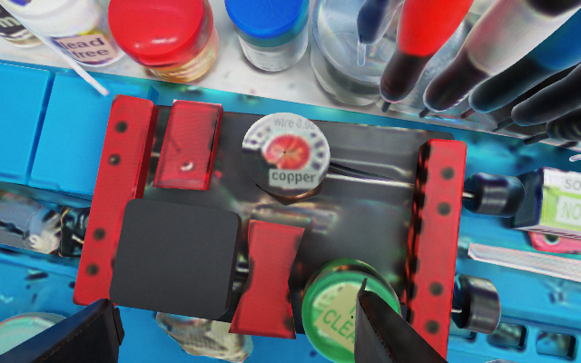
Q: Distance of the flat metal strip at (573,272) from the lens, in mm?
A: 141 millimeters
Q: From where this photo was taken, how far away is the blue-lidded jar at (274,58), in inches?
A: 5.9 inches
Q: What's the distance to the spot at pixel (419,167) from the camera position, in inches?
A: 5.2 inches
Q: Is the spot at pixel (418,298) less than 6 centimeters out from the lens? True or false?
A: false
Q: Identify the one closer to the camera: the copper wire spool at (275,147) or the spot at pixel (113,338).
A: the spot at pixel (113,338)
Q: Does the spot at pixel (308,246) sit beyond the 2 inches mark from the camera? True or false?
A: true
